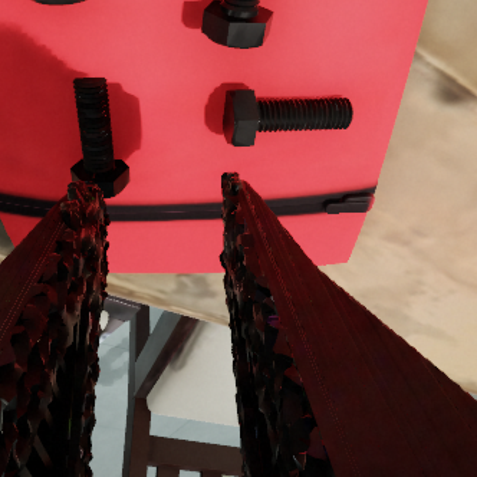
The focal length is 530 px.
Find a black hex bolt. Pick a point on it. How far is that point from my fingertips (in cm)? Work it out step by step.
Where the fingertips would meet: pixel (162, 203), depth ≈ 10.3 cm
Black hex bolt: pixel (239, 131), depth ≈ 12.1 cm
Forward = object depth - fingertip depth = 12.1 - 10.3 = 1.8 cm
Right of the fingertips ≈ 1.6 cm
Down from the fingertips ≈ -1.6 cm
Total distance = √(forward² + right² + down²) = √(1.8² + 1.6² + (-1.6)²) = 2.9 cm
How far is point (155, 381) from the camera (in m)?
0.89
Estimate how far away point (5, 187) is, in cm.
15.5
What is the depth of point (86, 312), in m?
0.09
